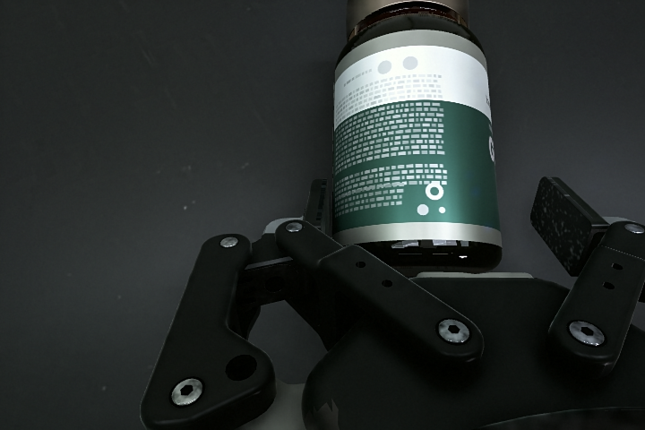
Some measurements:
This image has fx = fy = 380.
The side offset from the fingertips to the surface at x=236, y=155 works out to 9.2 cm left.
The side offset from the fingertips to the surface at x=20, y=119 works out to 20.7 cm left.
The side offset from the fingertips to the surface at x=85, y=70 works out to 17.7 cm left.
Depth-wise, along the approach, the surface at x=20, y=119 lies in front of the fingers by 3.9 cm.
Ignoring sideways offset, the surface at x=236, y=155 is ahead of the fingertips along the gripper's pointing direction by 2.6 cm.
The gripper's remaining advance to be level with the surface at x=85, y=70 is 5.9 cm.
